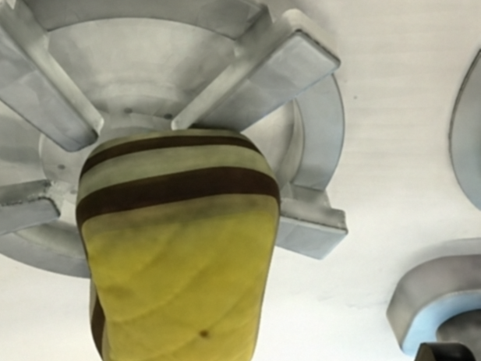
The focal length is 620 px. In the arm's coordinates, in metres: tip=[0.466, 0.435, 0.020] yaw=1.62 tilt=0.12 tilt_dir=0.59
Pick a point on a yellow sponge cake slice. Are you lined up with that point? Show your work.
Yellow sponge cake slice: pixel (195, 274)
Going straight down, the gripper lands at: (140, 49)
Offset right in the image ≈ 0.011 m
Offset up in the image ≈ -0.023 m
Image right, in the arm's axes = (cos(yaw), sin(yaw)) = (cos(1.62), sin(1.62)) = (-0.049, 0.999)
Image up, in the arm's axes = (-sin(yaw), cos(yaw)) = (-0.999, -0.049)
Move = offset right × image right + offset up × image up = 0.011 × (-0.049, 0.999) + (-0.023) × (-0.999, -0.049) = (0.022, 0.012) m
Target = tip + move = (0.466, 0.435) + (0.022, 0.012) = (0.488, 0.447) m
Distance to move = √(0.022² + 0.012²) = 0.025 m
Lined up (within 0.02 m)? 0.025 ≥ 0.02, so no
